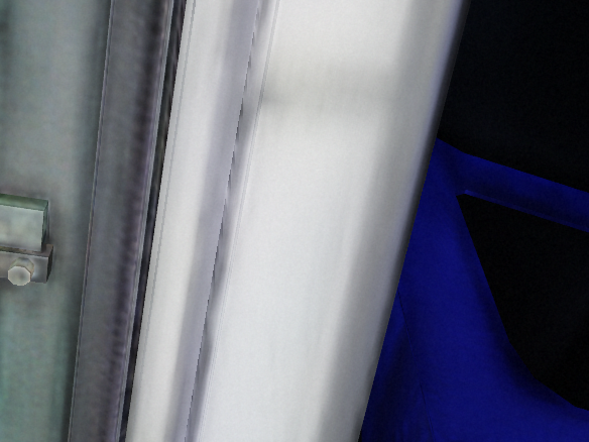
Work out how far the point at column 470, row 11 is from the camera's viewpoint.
Approx. 98.0 cm
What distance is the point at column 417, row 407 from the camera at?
Approx. 68.6 cm
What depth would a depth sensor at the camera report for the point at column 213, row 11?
Approx. 20.5 cm
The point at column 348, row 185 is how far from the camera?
Approx. 22.3 cm
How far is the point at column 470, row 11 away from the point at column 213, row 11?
Approx. 81.1 cm
